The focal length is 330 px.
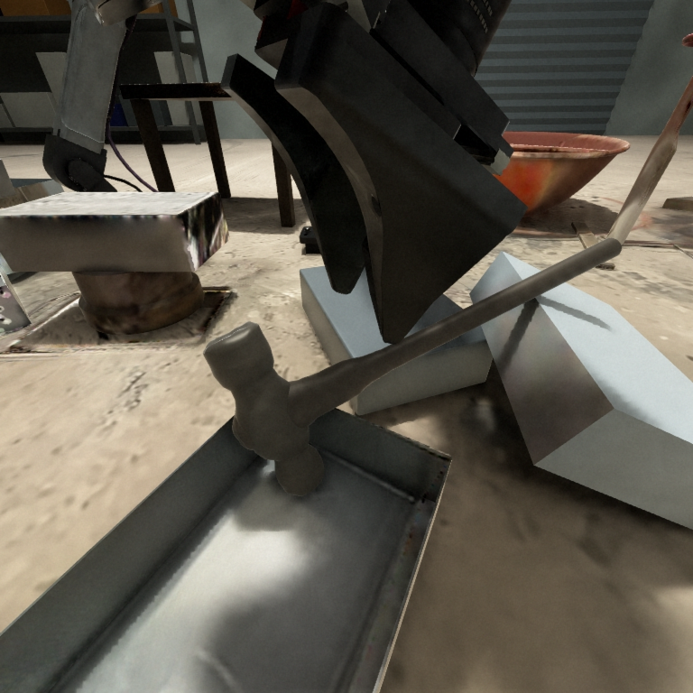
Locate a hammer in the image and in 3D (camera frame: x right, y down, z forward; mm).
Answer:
[263, 397], at (-46, 28, 181)

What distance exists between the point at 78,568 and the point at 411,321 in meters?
0.18

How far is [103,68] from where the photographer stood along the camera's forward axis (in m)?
0.49

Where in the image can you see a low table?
(141,90)

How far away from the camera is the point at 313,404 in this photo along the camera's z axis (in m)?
0.19

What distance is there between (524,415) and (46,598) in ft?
0.80

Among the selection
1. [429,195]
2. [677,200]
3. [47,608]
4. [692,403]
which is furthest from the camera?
[677,200]

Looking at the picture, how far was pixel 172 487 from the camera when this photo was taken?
0.580ft

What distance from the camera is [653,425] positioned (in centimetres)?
15.1

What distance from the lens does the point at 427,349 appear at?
0.21 meters

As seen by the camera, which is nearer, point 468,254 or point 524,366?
point 468,254

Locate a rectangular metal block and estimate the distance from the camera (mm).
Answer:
[149,250], 334 mm

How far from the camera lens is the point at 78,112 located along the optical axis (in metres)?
0.49

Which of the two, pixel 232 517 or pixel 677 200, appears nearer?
pixel 232 517

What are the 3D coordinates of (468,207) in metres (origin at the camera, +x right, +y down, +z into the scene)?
(0.044, -0.050, 0.120)

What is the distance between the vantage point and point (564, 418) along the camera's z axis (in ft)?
0.56

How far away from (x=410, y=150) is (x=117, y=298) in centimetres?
37.1

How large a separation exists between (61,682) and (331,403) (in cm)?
17.1

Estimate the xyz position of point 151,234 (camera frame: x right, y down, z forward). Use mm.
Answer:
(-192, -110, 325)

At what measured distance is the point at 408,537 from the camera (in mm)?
195
